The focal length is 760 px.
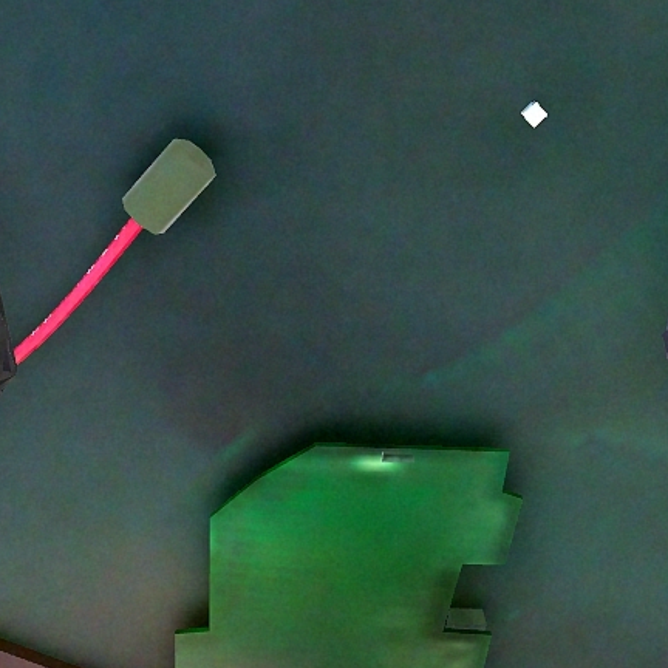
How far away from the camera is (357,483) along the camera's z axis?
0.474ft

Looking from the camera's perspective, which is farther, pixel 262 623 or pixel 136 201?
pixel 262 623

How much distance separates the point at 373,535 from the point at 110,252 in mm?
74

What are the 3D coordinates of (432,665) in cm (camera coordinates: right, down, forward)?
(2.2, 7.5, 17.1)

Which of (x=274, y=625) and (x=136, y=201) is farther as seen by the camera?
(x=274, y=625)

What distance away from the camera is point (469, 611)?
6.68 inches

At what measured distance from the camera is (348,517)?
148 millimetres

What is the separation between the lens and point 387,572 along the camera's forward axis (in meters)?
0.156

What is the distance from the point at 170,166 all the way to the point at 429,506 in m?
0.080

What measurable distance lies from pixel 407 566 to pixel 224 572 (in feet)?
0.122

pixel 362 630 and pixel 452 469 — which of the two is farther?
pixel 362 630

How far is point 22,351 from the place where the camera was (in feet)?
0.434

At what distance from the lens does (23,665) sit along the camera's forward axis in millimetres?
170

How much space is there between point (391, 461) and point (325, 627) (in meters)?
0.047

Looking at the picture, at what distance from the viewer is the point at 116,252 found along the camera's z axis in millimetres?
123

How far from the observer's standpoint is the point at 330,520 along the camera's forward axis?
5.85 inches

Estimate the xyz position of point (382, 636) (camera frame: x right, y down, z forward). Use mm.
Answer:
(11, 66, 165)
